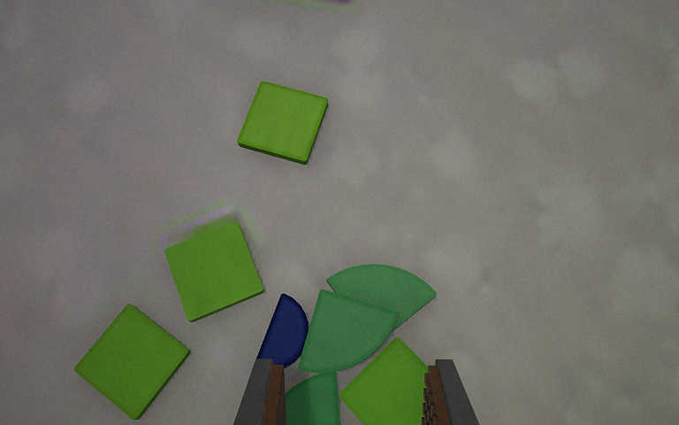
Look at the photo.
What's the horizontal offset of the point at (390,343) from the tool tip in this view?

right 1.2 cm

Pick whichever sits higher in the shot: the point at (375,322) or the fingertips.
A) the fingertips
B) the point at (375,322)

B

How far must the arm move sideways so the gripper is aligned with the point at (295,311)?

left 1.8 cm

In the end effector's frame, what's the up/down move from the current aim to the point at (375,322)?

up 0.4 cm

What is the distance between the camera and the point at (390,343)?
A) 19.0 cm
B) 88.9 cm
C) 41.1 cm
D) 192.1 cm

A

